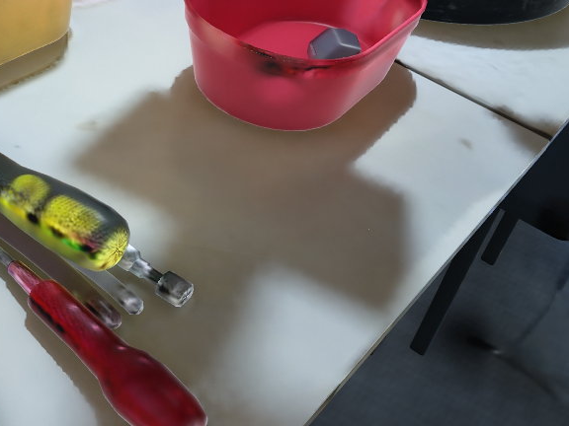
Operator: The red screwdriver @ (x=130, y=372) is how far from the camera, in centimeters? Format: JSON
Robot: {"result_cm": 30.0}
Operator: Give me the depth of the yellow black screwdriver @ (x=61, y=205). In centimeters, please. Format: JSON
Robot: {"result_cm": 34.1}
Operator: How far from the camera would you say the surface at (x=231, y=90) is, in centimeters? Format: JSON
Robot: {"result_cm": 46.8}
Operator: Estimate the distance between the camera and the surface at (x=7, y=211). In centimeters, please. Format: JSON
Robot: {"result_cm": 35.5}
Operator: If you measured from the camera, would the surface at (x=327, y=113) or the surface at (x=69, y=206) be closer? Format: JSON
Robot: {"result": "surface at (x=69, y=206)"}
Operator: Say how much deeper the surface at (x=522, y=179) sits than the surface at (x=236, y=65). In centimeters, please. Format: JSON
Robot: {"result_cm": 62.1}
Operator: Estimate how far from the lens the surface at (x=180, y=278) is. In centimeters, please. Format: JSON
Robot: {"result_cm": 36.1}
